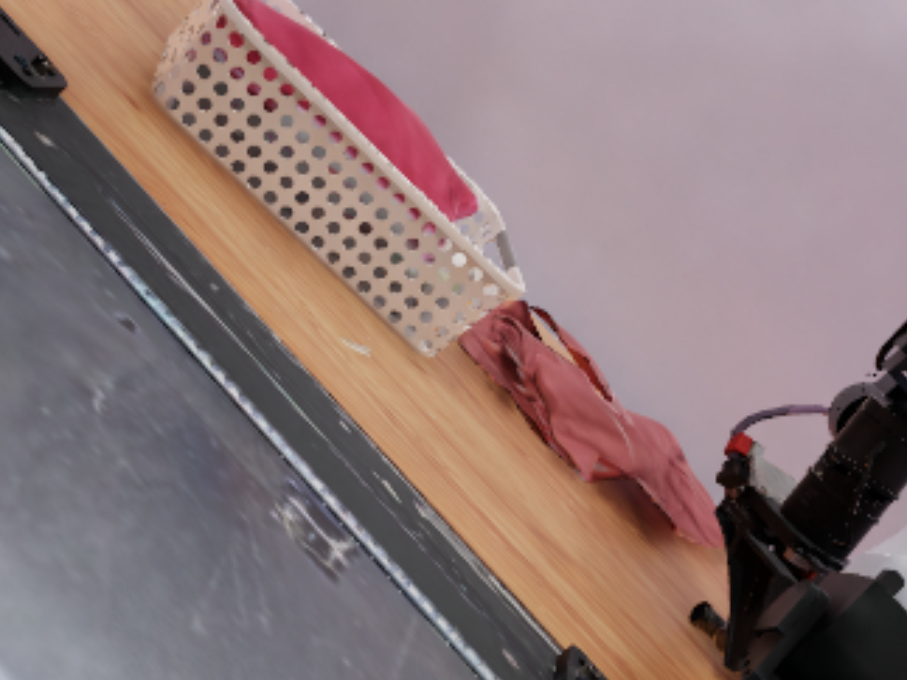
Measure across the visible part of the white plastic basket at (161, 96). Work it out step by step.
Real size ≈ 29.3 cm
Edge pixels: (186, 17), (484, 314)
Size in the image = √((484 − 186)² + (314 − 17)²) = 421 px
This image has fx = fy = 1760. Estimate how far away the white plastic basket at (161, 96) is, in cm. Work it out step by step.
Distance from the camera = focal length × real size / size in the image = 1760 × 29.3 / 421 = 122.5 cm
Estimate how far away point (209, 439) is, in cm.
79.5
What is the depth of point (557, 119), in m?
1.687
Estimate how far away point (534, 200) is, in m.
1.698
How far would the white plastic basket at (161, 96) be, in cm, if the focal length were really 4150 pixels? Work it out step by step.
Distance from the camera = focal length × real size / size in the image = 4150 × 29.3 / 421 = 288.8 cm
